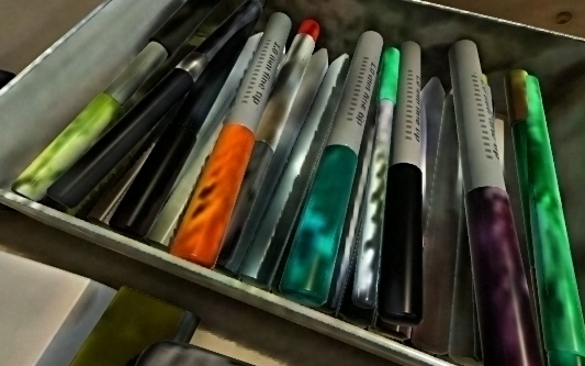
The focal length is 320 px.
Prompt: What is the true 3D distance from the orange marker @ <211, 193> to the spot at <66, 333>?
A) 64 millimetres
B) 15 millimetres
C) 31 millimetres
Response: A

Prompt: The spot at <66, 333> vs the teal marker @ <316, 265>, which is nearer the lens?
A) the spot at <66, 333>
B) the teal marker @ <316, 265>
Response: B

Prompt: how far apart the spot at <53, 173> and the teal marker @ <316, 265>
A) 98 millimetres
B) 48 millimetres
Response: A

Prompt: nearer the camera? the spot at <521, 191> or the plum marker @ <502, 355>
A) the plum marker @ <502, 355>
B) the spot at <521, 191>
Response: A

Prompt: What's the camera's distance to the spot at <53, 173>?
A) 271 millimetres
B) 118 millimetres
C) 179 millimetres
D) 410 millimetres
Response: B

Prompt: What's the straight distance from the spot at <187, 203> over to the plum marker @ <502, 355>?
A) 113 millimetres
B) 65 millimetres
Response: A

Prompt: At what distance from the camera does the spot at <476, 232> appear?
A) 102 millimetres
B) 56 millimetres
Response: A

